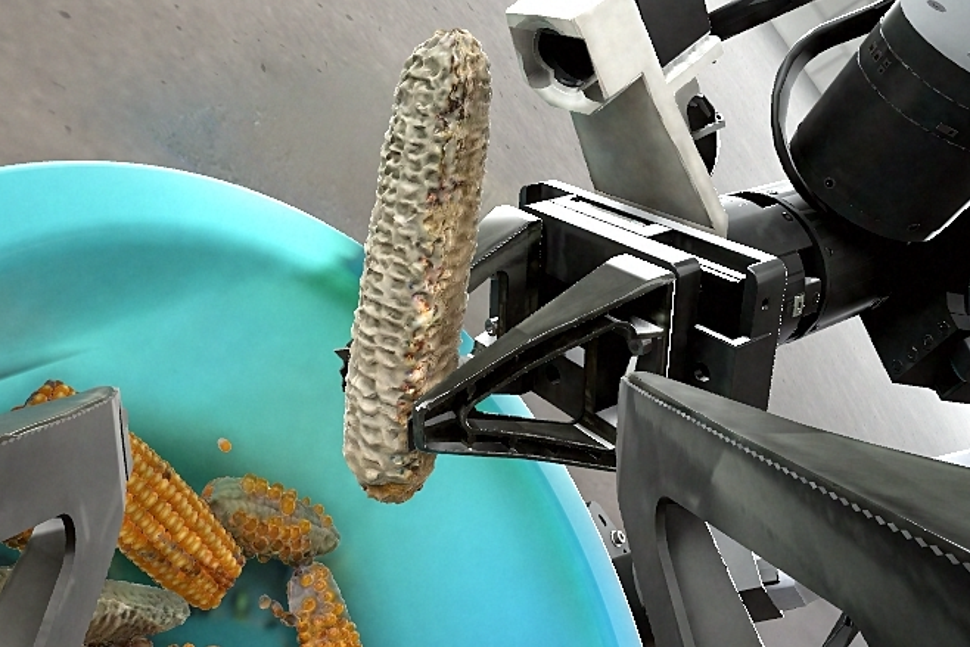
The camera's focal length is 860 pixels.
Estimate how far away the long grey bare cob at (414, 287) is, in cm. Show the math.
True size ≈ 12.5 cm
Edge pixels: (380, 502), (455, 28)
Size in the image = √((455 − 380)² + (502 − 28)²) = 480 px
Depth = focal length × true size / size in the image = 860 × 12.5 / 480 = 22.4 cm
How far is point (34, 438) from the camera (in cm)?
8.2
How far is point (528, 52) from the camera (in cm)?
24.7
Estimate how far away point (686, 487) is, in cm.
8.3
